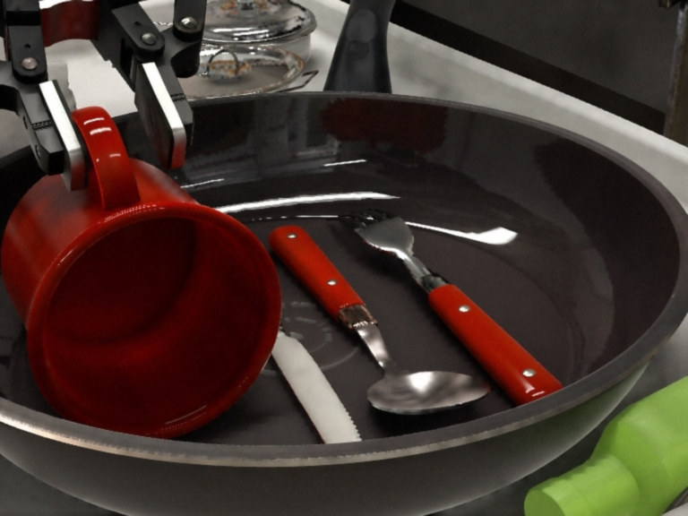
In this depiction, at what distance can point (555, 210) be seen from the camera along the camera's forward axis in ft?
1.811

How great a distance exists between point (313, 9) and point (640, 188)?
1.472 feet

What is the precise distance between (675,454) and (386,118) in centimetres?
28.5

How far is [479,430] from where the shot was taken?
34.5 cm

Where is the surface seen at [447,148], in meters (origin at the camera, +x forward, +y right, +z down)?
(0.593, 0.052, -0.055)

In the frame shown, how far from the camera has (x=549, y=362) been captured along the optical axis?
474mm

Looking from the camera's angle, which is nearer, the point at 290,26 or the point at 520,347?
the point at 520,347

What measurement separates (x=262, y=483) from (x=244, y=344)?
104 mm

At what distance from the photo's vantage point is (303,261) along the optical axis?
53.2 centimetres

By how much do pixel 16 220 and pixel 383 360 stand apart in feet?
0.499

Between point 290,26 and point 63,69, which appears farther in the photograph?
point 290,26

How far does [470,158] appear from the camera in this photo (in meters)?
0.587

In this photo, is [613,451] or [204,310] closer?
[613,451]

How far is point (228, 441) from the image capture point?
43.1 centimetres

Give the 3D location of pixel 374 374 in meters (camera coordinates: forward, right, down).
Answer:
(0.468, 0.012, 0.046)

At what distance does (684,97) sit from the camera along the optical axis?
0.748 metres

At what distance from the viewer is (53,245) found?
411mm
